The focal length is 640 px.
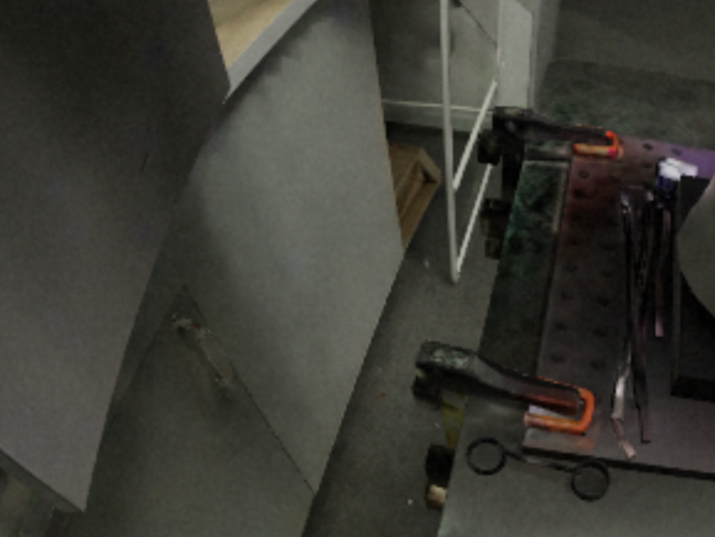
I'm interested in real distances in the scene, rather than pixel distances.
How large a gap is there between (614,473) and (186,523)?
1.892 feet

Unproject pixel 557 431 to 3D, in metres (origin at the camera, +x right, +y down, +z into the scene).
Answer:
(0.111, 0.092, 0.338)

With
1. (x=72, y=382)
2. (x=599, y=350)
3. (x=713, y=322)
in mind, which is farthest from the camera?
(x=599, y=350)

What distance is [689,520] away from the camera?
301 millimetres

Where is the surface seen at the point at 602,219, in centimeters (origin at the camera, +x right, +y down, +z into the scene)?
(17.8, -4.0, 44.8)

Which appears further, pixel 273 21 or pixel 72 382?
pixel 273 21

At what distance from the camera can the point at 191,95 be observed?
475 millimetres

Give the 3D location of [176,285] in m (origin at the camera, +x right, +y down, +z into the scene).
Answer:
(-0.196, 0.014, 0.677)

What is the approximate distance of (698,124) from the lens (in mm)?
529

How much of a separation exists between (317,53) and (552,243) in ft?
1.887

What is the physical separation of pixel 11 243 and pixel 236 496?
0.666m

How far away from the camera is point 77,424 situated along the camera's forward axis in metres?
0.317

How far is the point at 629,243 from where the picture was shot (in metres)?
0.415

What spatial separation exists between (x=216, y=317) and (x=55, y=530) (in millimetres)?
327

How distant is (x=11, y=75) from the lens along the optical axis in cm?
27.1

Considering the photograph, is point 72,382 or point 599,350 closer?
point 72,382

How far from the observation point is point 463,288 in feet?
5.065

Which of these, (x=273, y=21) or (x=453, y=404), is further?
(x=273, y=21)

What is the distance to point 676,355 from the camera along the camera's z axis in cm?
34.2

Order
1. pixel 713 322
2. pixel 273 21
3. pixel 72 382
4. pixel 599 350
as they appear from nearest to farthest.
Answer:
pixel 72 382 < pixel 713 322 < pixel 599 350 < pixel 273 21

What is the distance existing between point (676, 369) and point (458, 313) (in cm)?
116.6

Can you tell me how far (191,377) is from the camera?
73.1cm

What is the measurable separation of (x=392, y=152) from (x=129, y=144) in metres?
1.349
